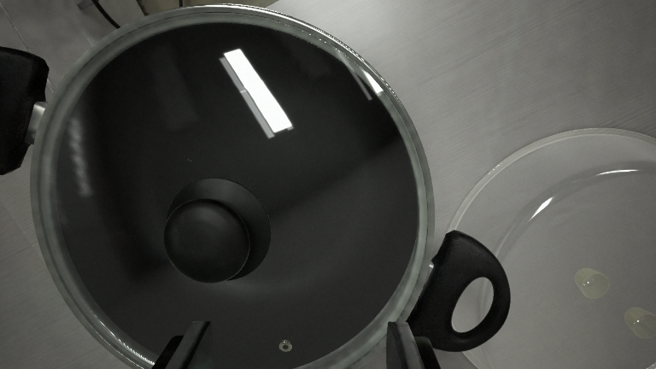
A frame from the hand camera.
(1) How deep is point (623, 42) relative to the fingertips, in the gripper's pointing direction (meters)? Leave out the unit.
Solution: 0.219
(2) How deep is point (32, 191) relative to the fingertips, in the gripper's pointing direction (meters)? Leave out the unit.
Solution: 0.102
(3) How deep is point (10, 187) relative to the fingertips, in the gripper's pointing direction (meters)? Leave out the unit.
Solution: 0.218
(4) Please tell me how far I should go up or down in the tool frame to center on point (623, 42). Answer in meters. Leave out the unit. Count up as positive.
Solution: 0.126
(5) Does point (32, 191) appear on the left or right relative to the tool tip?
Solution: left
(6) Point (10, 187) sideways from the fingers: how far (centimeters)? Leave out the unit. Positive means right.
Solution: -26.5
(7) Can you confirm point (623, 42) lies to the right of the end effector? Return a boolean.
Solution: true
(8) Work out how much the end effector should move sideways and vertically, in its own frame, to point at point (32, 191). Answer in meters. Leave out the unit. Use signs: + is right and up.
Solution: [-0.168, 0.031]
